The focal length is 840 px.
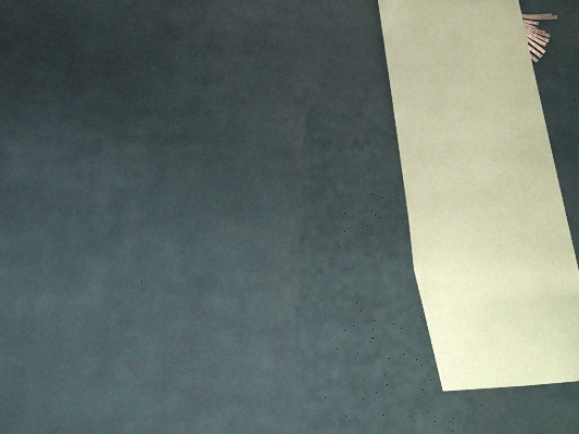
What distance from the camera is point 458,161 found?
1.231 feet

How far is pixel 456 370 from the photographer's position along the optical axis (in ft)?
1.099

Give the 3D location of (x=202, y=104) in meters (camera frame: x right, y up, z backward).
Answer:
(-0.040, 0.052, -0.391)

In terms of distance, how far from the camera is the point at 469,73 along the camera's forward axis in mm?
395

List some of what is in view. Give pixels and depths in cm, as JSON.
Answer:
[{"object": "paper tag", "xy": [474, 304], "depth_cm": 34.7}]

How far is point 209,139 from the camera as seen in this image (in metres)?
0.383

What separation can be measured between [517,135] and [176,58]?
16.4 cm

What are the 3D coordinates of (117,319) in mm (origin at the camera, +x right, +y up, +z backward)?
(-71, -42, -346)

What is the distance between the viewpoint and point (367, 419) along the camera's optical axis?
1.075 ft

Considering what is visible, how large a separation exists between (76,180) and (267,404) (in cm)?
13.2

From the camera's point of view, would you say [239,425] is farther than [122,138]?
No

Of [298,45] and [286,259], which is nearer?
[286,259]

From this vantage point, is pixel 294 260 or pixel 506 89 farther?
pixel 506 89

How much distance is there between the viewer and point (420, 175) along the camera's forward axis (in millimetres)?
373

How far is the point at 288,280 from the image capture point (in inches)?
13.89

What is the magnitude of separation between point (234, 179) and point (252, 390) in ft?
0.313

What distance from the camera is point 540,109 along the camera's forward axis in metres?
0.387

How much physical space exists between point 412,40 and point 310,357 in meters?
0.164
